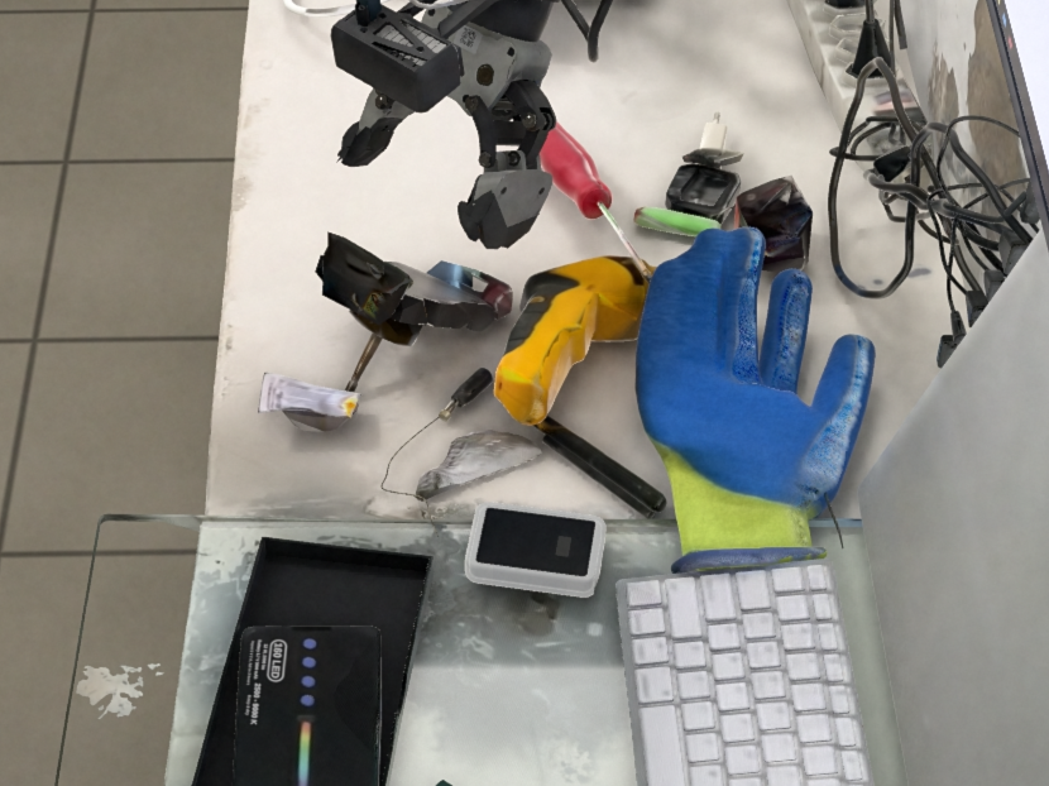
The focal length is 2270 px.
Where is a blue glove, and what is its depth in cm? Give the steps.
Position in the image: (731, 492)
Edges: (638, 405), (870, 384)
Apparent span = √((870 − 638)² + (405 − 384)²) = 233 px
Real span ≈ 13.7 cm
Distance = focal length × real span / apparent span = 2270 × 13.7 / 233 = 133.5 cm
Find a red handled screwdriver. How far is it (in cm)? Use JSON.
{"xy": [560, 147], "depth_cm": 146.3}
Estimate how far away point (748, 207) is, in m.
1.412
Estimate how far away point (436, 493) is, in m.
1.291
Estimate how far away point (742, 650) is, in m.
1.177
